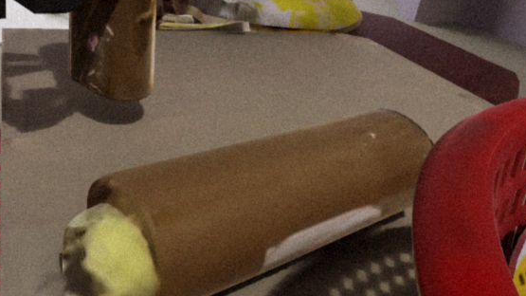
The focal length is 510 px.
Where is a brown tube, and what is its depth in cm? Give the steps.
Pixel: (361, 176)
Edges: (251, 140), (281, 264)
Size in pixels = sqrt((281 - 251)^2 + (264 - 140)^2) = 128 px
Physical size ≈ 5.2 cm
Depth = focal length * physical size / size in pixels = 510 * 5.2 / 128 = 20.7 cm
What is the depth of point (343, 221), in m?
0.215
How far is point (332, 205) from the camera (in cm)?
20.8
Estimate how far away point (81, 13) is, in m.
0.295
